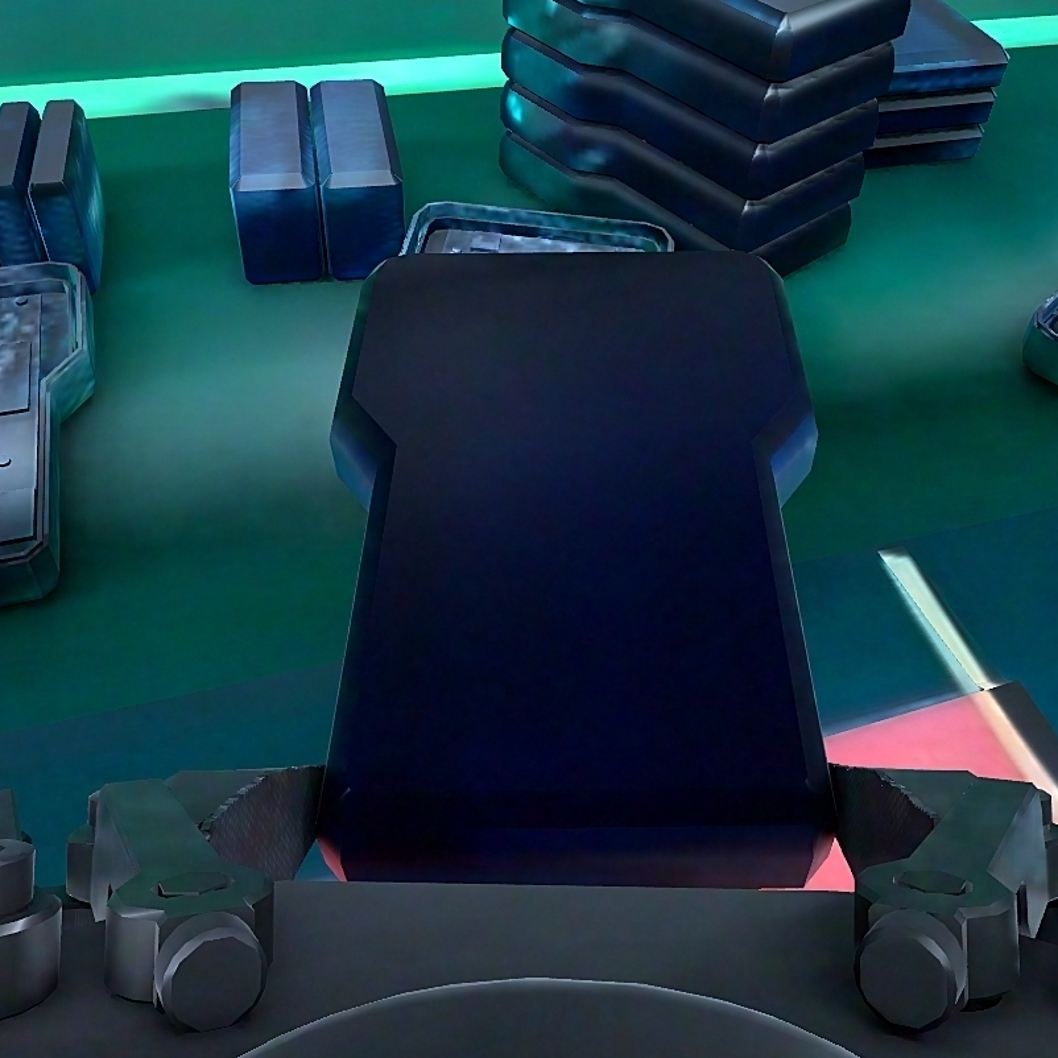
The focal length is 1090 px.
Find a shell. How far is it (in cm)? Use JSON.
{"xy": [633, 439], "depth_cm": 21.1}
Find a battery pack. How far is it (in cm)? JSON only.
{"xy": [282, 223], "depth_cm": 41.7}
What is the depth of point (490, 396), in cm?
22.0
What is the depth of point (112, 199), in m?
0.47
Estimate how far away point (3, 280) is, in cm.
39.6
